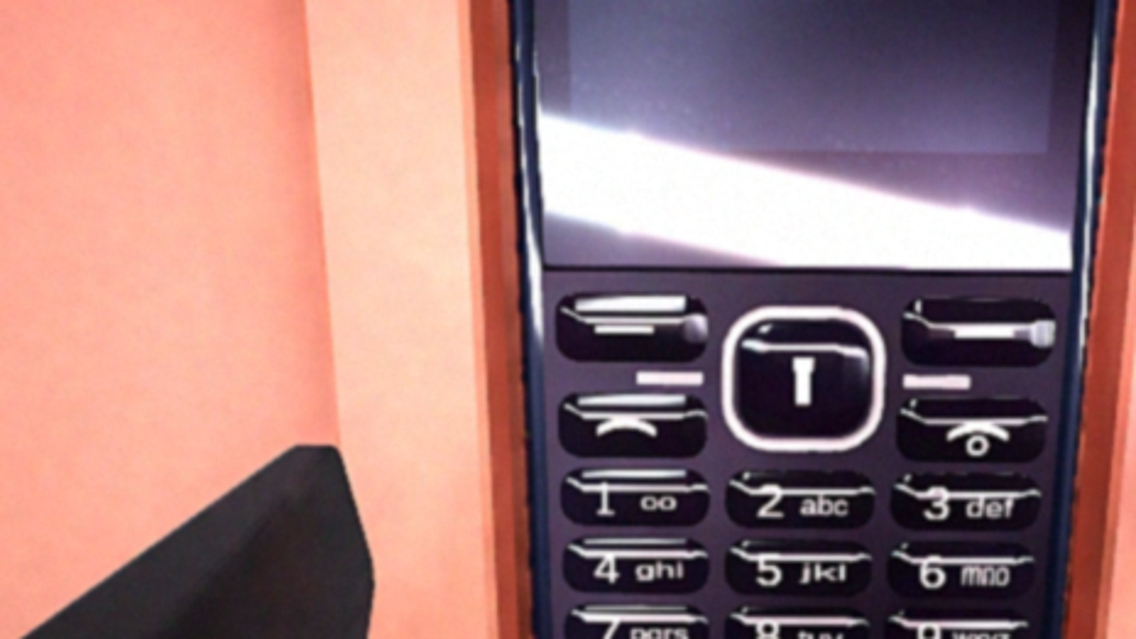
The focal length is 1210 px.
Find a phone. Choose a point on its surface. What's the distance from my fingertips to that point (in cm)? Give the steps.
Where the fingertips would meet: pixel (780, 509), depth ~ 8.7 cm
Phone: pixel (806, 28), depth ~ 10.7 cm
Forward = object depth - fingertip depth = 10.7 - 8.7 = 2.0 cm
Right of the fingertips ~ 0.3 cm
Down from the fingertips ~ -4.1 cm
Distance = sqrt(forward**2 + right**2 + down**2) = sqrt(2.0**2 + 0.3**2 + (-4.1)**2) = 4.6 cm
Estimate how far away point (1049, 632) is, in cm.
12.2
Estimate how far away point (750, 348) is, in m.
0.115
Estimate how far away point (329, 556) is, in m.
0.081
